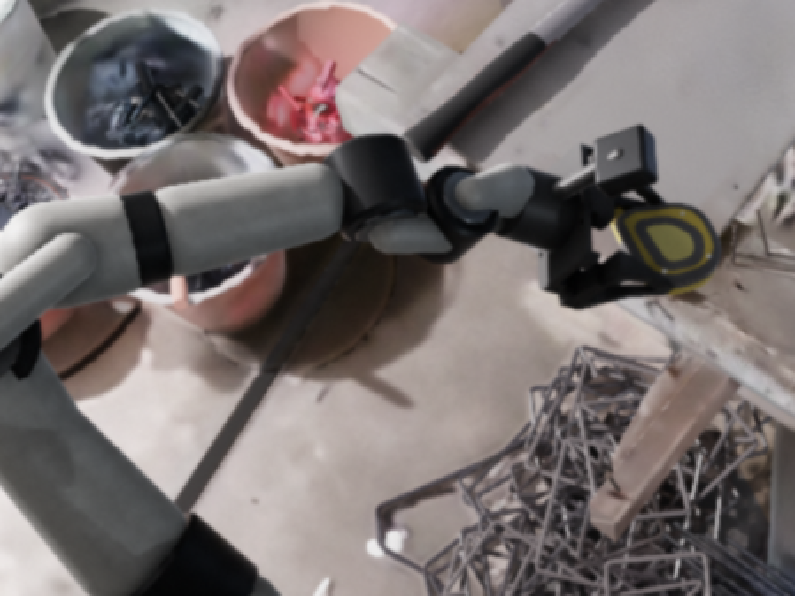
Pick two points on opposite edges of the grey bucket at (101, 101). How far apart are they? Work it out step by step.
Actual span: about 28.8 cm
Edge pixels: (48, 119), (222, 55)
Apparent span = sqrt((222 - 48)^2 + (119 - 55)^2) = 185 px
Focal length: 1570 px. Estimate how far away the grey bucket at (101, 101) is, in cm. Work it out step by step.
Distance from the camera = focal length * actual span / apparent span = 1570 * 28.8 / 185 = 244.4 cm
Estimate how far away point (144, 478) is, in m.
1.040
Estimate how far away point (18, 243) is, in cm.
99.8
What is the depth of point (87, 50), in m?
2.553
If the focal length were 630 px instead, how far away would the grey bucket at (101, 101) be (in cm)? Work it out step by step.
Distance from the camera = focal length * actual span / apparent span = 630 * 28.8 / 185 = 98.1 cm
